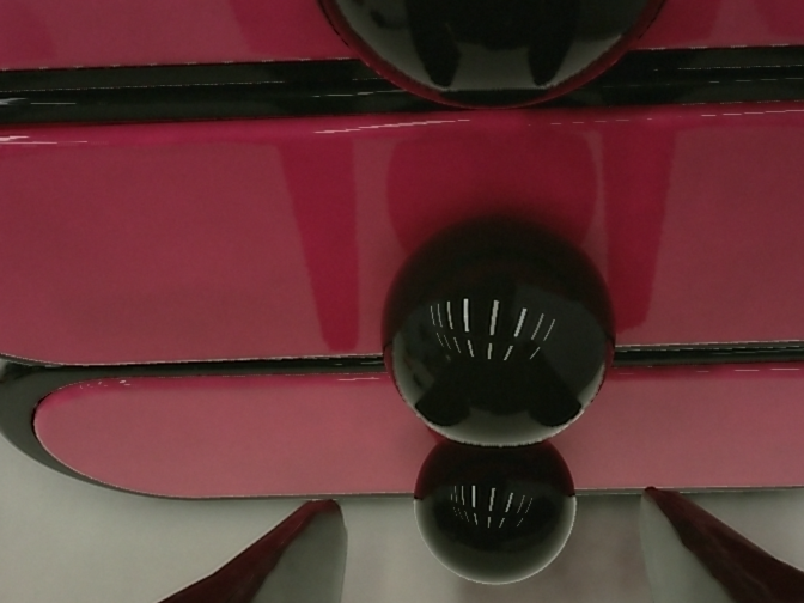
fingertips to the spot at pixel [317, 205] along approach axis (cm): 0.6
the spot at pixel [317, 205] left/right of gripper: left
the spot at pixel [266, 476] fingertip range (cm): 6.1
